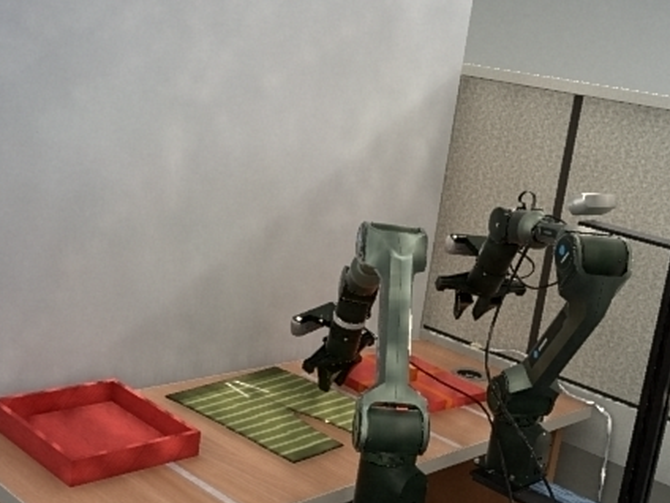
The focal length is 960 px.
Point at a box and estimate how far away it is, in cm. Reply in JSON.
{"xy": [75, 418], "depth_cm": 147.7}
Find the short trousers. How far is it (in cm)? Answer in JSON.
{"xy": [272, 419], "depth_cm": 158.9}
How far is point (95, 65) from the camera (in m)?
1.430
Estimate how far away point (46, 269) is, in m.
1.457
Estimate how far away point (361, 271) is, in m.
1.556
